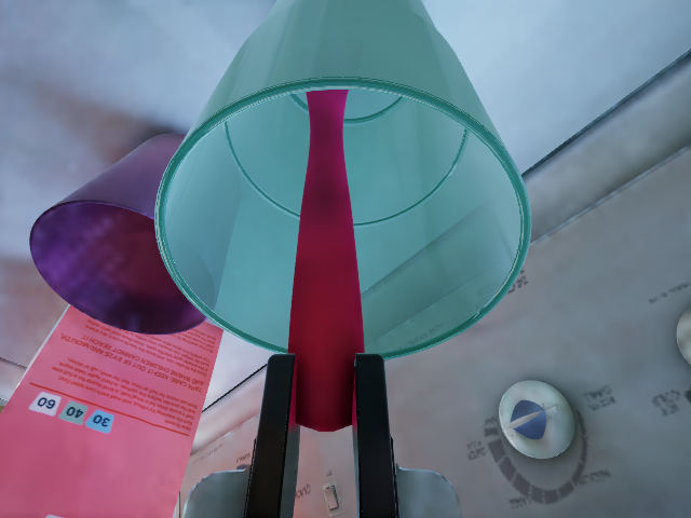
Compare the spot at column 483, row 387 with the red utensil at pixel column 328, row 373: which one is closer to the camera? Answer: red utensil at pixel column 328, row 373
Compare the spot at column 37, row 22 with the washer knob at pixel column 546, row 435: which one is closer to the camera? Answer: spot at column 37, row 22
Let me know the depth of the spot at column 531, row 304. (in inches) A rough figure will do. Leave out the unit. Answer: 10
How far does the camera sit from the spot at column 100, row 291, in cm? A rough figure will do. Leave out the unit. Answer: 21
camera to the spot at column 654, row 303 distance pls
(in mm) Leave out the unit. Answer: 205
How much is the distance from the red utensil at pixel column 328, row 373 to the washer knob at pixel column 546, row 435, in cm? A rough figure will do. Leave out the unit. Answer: 17
